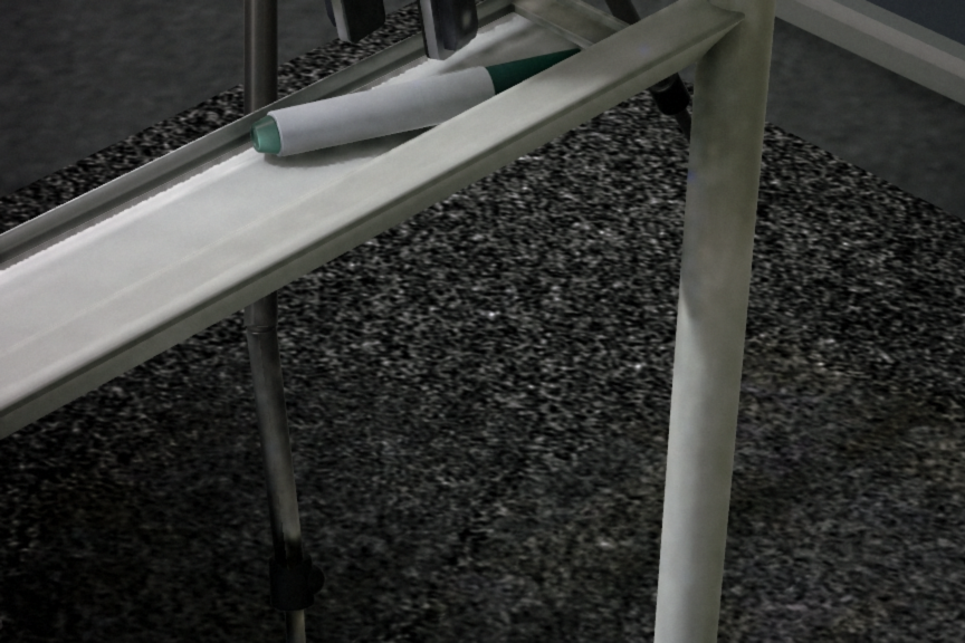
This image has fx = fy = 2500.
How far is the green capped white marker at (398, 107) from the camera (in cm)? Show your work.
Real size ≈ 9.8 cm
Endpoints: (251, 140), (493, 87)
Size in pixels = √((493 − 251)² + (140 − 87)²) = 248 px
Depth = focal length × real size ÷ size in pixels = 2500 × 9.8 ÷ 248 = 98.8 cm
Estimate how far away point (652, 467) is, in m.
1.85
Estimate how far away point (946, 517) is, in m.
1.81
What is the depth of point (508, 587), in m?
1.74
